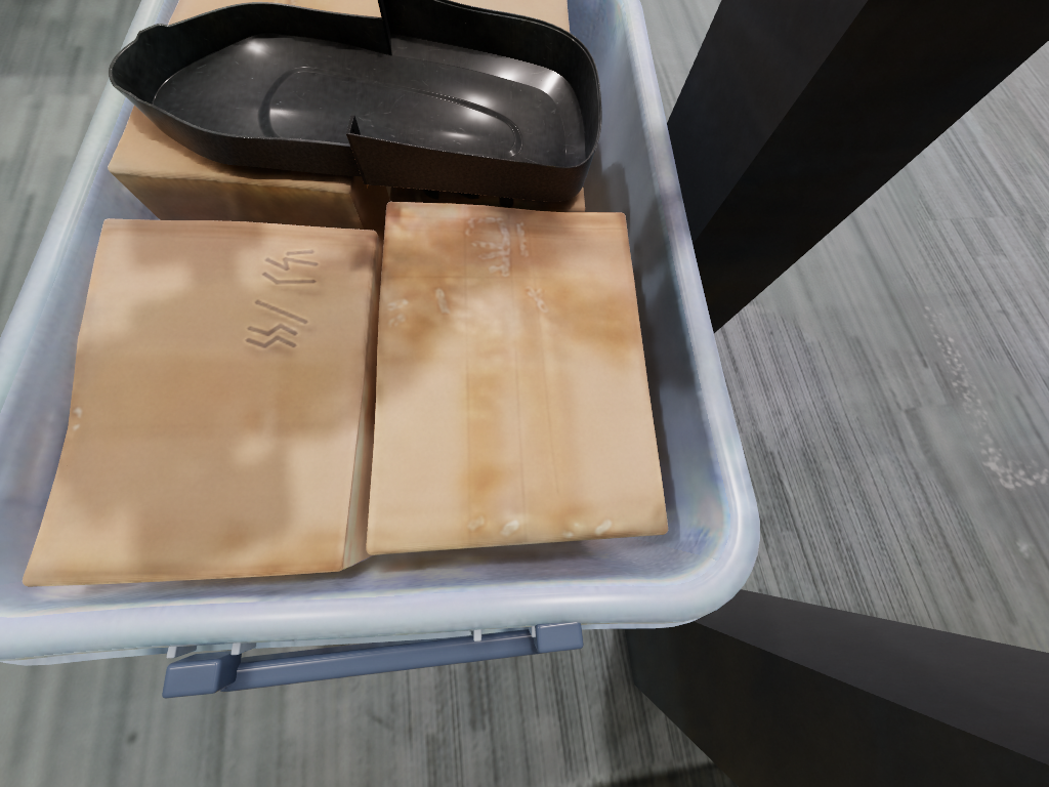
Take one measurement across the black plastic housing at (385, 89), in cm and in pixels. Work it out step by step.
Real size ≈ 33.7 cm
Edge pixels: (109, 64), (602, 110)
Size in the image = sqrt((602 - 109)^2 + (110 - 64)^2) = 495 px
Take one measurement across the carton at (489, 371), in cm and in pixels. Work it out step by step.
Real size ≈ 16.2 cm
Edge pixels: (377, 379), (644, 360)
Size in the image = sqrt((644 - 377)^2 + (379 - 360)^2) = 268 px
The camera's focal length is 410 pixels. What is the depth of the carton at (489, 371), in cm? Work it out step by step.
Depth = focal length * real size / size in the image = 410 * 16.2 / 268 = 24.8 cm
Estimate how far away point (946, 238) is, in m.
1.072
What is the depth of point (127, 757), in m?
0.577
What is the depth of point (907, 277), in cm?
101.4
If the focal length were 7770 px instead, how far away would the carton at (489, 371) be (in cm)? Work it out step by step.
Depth = focal length * real size / size in the image = 7770 * 16.2 / 268 = 469.7 cm
